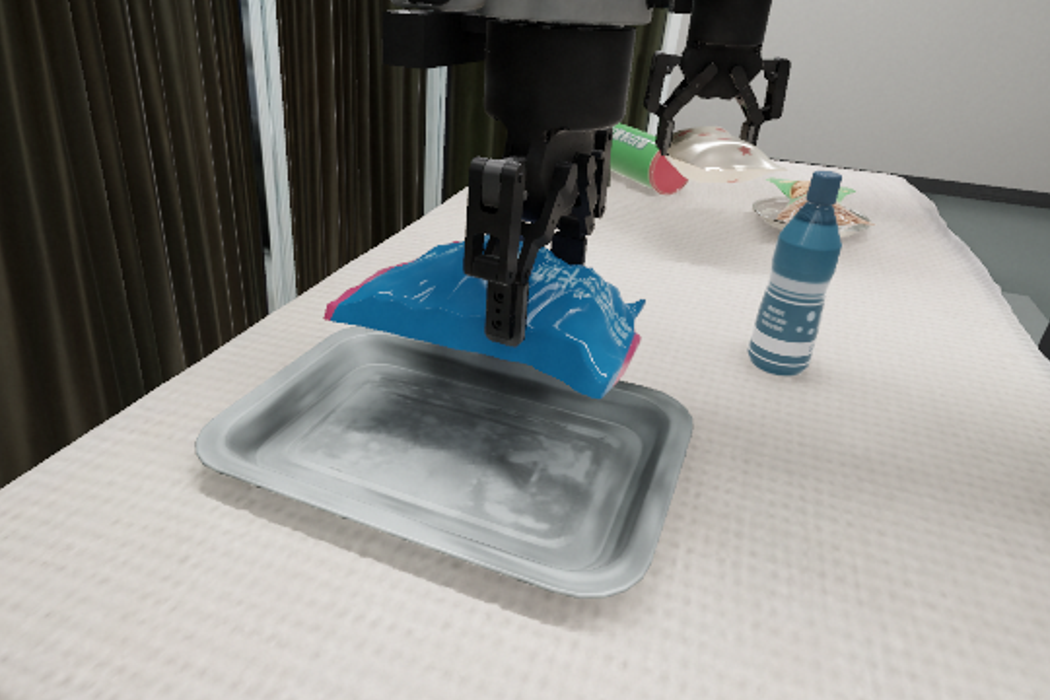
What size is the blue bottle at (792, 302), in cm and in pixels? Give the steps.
Real size ≈ 13.1 cm
Endpoints: (773, 374), (819, 206)
Size in pixels = √((819 − 773)² + (374 − 206)²) = 174 px
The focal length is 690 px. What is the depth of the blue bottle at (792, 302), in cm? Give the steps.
Distance from the camera = focal length × real size ÷ size in pixels = 690 × 13.1 ÷ 174 = 51.9 cm
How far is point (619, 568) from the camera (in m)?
0.321
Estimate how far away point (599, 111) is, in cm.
33.4
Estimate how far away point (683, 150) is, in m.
0.705
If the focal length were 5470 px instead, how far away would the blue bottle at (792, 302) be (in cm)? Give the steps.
Distance from the camera = focal length × real size ÷ size in pixels = 5470 × 13.1 ÷ 174 = 411.8 cm
